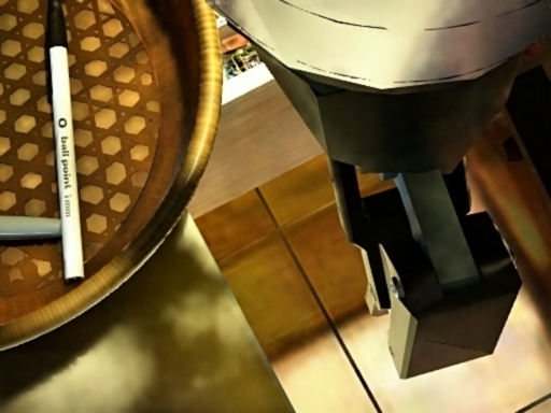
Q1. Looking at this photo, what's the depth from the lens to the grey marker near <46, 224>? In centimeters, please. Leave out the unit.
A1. 50.9

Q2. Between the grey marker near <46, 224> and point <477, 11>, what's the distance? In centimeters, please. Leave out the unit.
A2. 36.8

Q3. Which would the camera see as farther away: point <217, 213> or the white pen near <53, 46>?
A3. point <217, 213>

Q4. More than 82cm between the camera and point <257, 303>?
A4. Yes.

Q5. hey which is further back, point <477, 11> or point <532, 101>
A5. point <532, 101>

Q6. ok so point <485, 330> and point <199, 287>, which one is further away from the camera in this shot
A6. point <199, 287>

